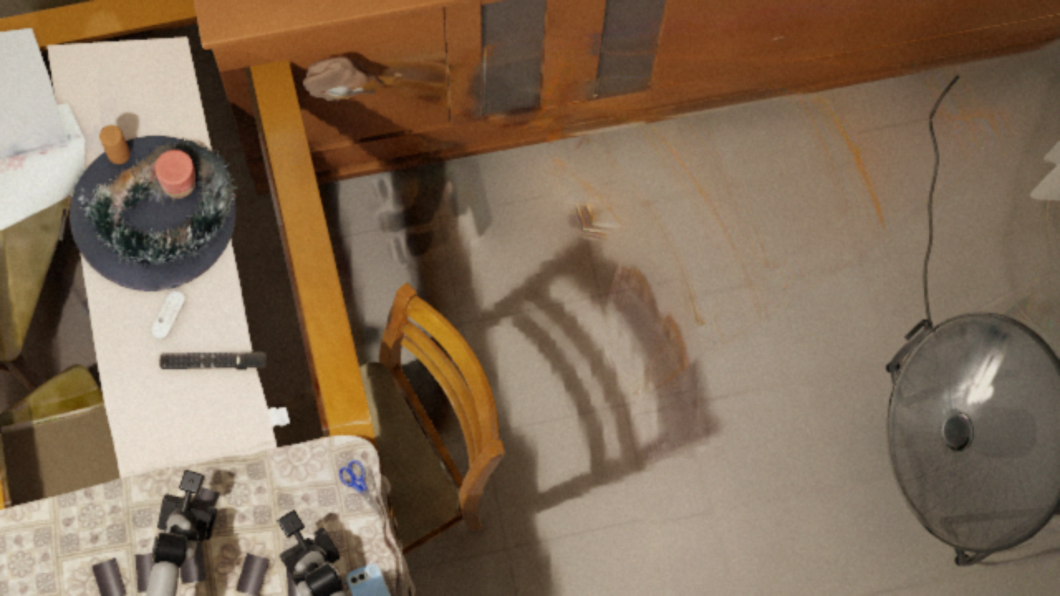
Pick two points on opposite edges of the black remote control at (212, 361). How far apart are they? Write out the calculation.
Physical size: about 23.0 cm
Endpoints: (159, 362), (266, 360)
Size in the image = sqrt((266 - 159)^2 + (362 - 360)^2) = 107 px
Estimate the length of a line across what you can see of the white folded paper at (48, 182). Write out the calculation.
Physical size: about 14.4 cm
Endpoints: (21, 154), (64, 198)
Size in the image = sqrt((64 - 21)^2 + (198 - 154)^2) = 62 px
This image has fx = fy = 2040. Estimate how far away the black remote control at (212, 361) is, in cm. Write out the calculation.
Depth = focal length * physical size / size in the image = 2040 * 23.0 / 107 = 438.5 cm
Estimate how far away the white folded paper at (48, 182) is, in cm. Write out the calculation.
Depth = focal length * physical size / size in the image = 2040 * 14.4 / 62 = 473.8 cm
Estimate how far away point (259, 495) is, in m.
4.308
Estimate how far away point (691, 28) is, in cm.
490.9
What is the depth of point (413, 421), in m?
4.699
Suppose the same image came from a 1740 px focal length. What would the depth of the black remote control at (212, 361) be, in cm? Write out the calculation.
Depth = focal length * physical size / size in the image = 1740 * 23.0 / 107 = 374.0 cm
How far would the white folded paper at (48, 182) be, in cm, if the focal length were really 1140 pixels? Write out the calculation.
Depth = focal length * physical size / size in the image = 1140 * 14.4 / 62 = 264.8 cm
